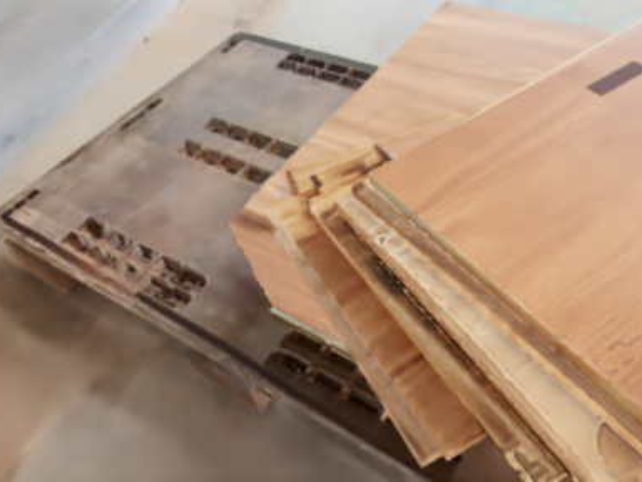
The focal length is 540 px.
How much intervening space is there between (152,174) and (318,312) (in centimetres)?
55.4

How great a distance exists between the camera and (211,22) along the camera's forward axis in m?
1.849

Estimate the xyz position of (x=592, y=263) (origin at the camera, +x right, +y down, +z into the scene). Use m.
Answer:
(0.219, 0.018, 0.438)

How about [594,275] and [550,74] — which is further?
[550,74]

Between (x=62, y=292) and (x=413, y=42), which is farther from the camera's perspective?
(x=62, y=292)

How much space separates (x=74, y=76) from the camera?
1697mm

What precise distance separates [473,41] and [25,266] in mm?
994

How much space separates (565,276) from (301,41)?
4.787ft

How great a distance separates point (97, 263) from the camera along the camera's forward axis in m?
0.979

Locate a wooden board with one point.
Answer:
(403, 233)

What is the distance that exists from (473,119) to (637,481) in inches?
14.70

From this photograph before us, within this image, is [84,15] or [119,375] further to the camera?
[84,15]

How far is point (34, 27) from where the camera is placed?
1949 millimetres

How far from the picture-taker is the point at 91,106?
1574mm

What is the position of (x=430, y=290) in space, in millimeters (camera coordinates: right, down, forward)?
(94, 42, 468)

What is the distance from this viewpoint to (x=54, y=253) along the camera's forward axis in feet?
3.299

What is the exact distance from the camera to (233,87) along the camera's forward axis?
1.318 meters

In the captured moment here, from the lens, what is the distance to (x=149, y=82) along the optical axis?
5.346ft
